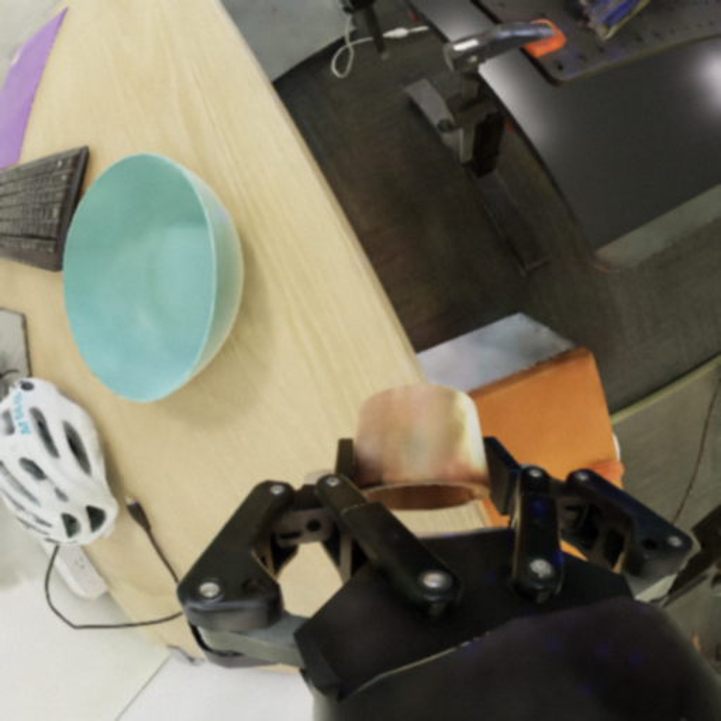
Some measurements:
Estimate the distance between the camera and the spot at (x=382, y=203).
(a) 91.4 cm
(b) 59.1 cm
a
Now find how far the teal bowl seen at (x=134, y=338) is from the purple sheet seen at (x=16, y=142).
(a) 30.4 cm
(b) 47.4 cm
b
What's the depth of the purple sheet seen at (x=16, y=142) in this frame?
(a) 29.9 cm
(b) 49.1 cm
a
